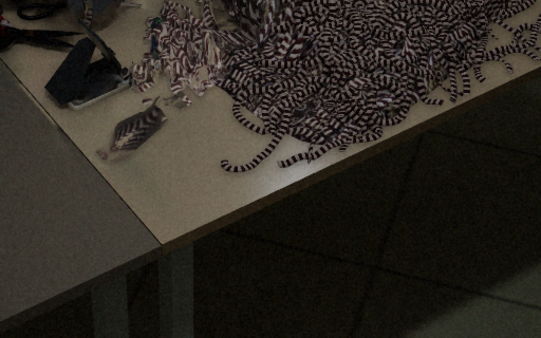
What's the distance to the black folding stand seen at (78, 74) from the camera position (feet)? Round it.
Approximately 8 feet.
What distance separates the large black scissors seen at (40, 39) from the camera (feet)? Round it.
9 feet, roughly.
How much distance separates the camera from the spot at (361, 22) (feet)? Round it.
Maybe 9 feet.
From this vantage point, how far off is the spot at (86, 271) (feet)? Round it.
The camera is 7 feet from the spot at (86, 271).
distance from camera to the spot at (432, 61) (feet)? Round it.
I'd say 8 feet.
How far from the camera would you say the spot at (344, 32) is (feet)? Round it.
Looks like 8 feet.
